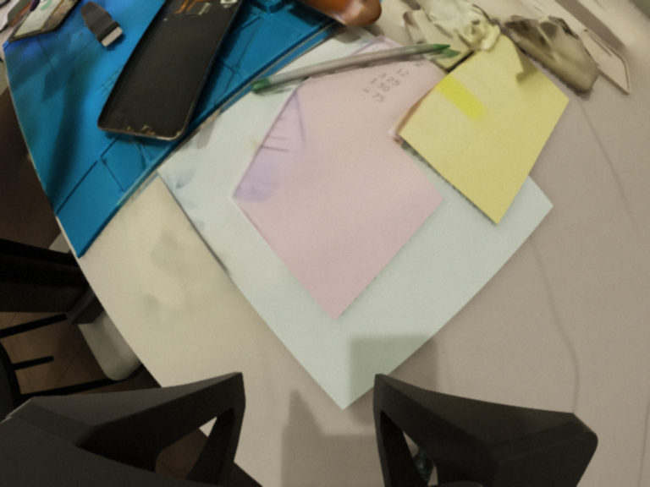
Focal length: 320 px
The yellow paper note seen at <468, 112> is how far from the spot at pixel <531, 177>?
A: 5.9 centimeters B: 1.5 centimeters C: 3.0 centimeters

A: 5.9 centimeters

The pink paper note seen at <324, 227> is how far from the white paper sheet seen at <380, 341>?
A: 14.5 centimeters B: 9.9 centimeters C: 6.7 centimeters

C: 6.7 centimeters

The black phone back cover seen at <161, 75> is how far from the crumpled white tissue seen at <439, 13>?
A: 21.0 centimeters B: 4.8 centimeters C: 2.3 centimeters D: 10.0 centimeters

A: 21.0 centimeters

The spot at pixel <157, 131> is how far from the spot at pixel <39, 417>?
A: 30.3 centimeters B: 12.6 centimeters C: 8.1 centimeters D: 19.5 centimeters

D: 19.5 centimeters

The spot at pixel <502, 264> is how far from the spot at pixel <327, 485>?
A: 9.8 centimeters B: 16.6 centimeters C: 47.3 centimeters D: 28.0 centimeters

B: 16.6 centimeters

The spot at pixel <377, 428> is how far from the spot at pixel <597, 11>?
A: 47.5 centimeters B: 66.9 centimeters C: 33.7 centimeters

A: 47.5 centimeters

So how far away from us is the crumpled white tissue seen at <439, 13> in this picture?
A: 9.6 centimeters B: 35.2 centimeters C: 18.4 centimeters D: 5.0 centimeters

C: 18.4 centimeters

